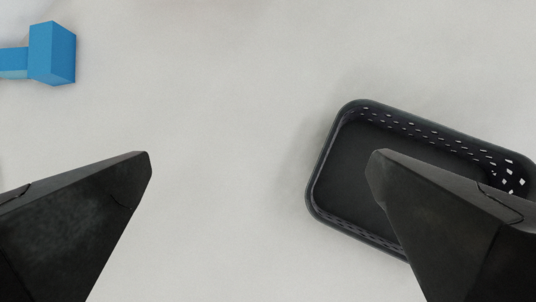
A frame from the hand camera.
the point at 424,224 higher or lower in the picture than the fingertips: Lower
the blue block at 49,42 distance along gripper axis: 32.0 cm
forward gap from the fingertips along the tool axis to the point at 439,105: 22.7 cm
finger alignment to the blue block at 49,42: 31.2 cm left and 2.4 cm up
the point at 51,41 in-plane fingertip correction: 31.0 cm left and 2.5 cm up
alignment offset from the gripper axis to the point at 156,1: 16.9 cm left and 8.0 cm up
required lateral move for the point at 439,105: Right
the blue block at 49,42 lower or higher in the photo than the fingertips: Higher
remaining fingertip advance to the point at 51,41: 32.1 cm
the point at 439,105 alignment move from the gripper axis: 21.4 cm right and 4.1 cm down
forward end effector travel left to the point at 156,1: 37.8 cm
